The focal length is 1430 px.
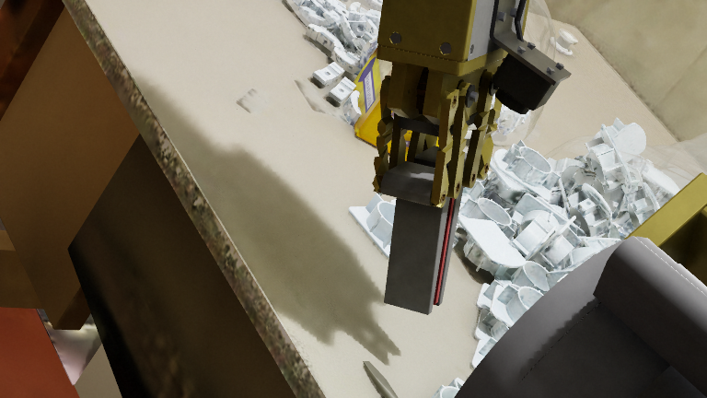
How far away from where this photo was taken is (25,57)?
920mm

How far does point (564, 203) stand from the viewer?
2.911ft

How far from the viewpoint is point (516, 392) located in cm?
29.2

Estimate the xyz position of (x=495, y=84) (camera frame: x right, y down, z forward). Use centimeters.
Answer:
(6.3, -5.1, 63.4)

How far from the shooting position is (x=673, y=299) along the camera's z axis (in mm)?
276

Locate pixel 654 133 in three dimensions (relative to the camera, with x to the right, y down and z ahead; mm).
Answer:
(256, -56, 1212)

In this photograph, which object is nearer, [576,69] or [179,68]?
[179,68]

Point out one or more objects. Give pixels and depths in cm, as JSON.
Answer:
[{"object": "small white knob", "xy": [560, 44], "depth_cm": 123.6}]

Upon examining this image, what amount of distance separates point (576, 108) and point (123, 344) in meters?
0.50

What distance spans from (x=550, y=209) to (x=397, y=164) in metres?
0.24

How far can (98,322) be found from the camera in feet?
2.63

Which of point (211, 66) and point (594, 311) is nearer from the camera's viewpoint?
point (594, 311)

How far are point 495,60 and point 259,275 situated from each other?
0.15 meters

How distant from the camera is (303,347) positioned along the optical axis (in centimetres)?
66.2

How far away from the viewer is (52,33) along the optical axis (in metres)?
0.91

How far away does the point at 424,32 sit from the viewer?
1.988ft

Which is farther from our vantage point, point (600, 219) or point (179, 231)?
point (600, 219)

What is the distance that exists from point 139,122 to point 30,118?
0.19m
